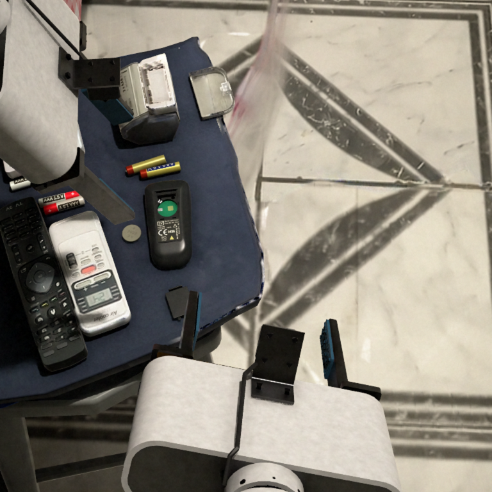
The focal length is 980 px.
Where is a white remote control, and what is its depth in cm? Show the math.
Location: (69, 235)
Edge pixels: (64, 282), (115, 265)
Apparent size = sqrt((115 - 64)^2 + (282 - 265)^2) = 54 px
Actual size ≈ 5.2 cm
Distance from the camera = focal length * actual size / apparent size = 980 * 5.2 / 54 = 94.4 cm
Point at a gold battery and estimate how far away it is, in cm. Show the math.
Location: (161, 159)
Edge pixels: (125, 171), (165, 158)
Apparent size = sqrt((165 - 125)^2 + (171 - 158)^2) = 42 px
Actual size ≈ 4.4 cm
Distance from the camera = focal length * actual size / apparent size = 980 * 4.4 / 42 = 102.7 cm
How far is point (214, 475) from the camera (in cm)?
55.6
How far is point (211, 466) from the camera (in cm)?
55.3
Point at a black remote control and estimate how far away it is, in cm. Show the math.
Location: (23, 230)
Edge pixels: (18, 291), (62, 277)
Apparent size = sqrt((62 - 18)^2 + (291 - 277)^2) = 46 px
Actual size ≈ 4.5 cm
Distance from the camera = focal length * actual size / apparent size = 980 * 4.5 / 46 = 95.9 cm
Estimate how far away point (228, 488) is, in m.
0.551
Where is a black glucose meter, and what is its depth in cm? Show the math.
Location: (175, 209)
Edge pixels: (148, 225), (191, 223)
Apparent size = sqrt((191 - 148)^2 + (225 - 223)^2) = 43 px
Actual size ≈ 4.4 cm
Distance from the camera = focal length * actual size / apparent size = 980 * 4.4 / 43 = 100.3 cm
